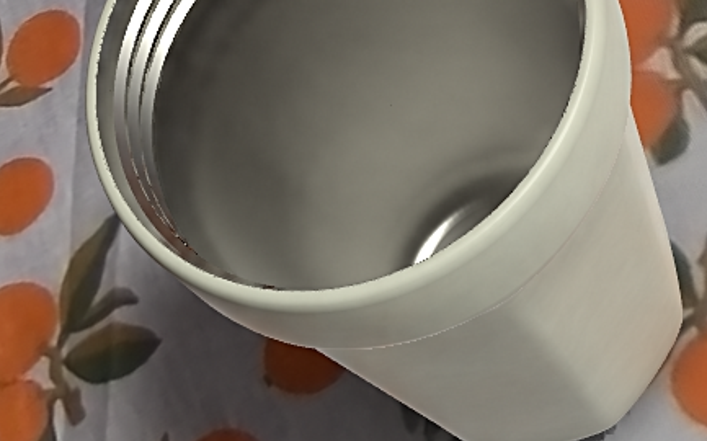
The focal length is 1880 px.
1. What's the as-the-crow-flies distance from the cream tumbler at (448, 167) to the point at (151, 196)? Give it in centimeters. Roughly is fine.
11 cm
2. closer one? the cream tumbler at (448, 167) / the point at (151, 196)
The point at (151, 196)
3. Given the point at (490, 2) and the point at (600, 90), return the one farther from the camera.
The point at (490, 2)
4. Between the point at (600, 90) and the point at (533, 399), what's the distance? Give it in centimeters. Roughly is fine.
9 cm
